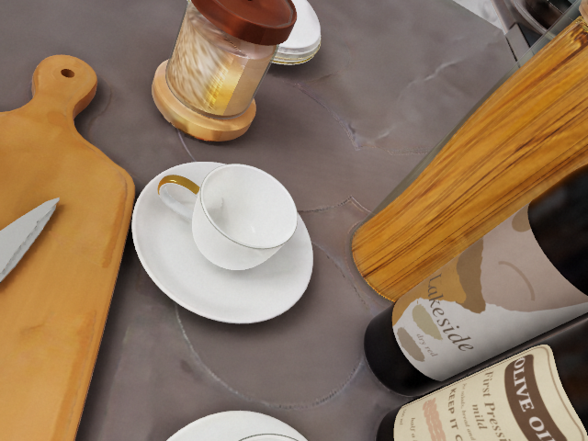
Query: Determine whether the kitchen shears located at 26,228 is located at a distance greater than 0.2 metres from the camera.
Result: yep
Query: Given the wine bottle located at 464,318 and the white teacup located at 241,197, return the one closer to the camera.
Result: Looks like the wine bottle.
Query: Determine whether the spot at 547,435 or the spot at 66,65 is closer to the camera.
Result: the spot at 547,435
